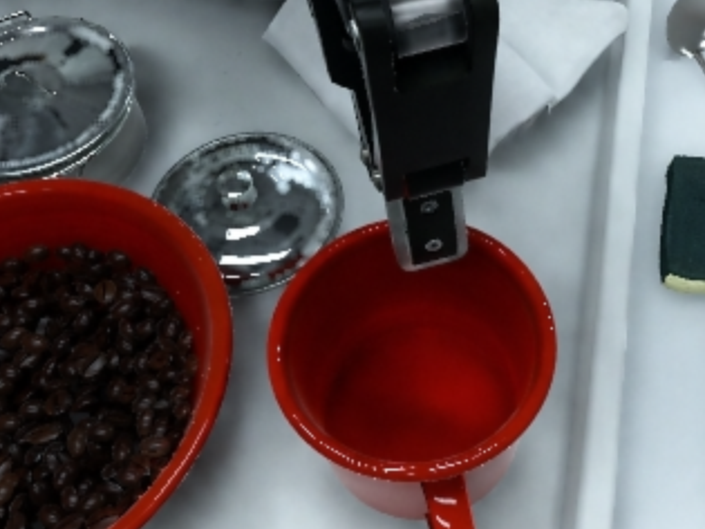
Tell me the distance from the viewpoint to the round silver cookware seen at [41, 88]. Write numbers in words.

Thirty-six centimetres.

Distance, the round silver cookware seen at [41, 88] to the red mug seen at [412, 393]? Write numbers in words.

Twenty-two centimetres.

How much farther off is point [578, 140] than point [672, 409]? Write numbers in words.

Seven centimetres.

